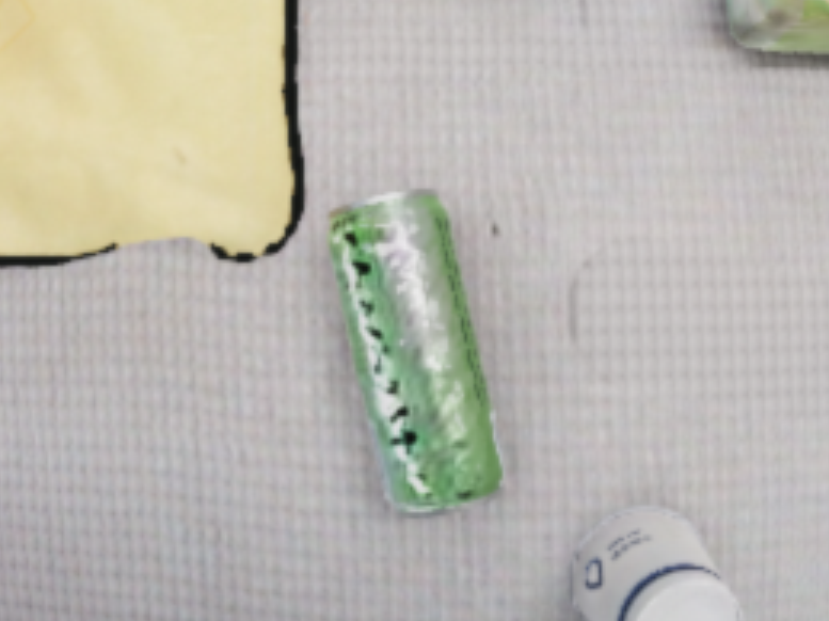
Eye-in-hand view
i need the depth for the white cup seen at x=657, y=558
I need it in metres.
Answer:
About 0.328 metres.
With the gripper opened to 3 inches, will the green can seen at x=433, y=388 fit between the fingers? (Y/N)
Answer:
Y.
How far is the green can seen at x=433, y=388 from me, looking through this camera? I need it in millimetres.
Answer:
About 334 millimetres.
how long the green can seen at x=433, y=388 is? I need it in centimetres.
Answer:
About 13.9 centimetres.
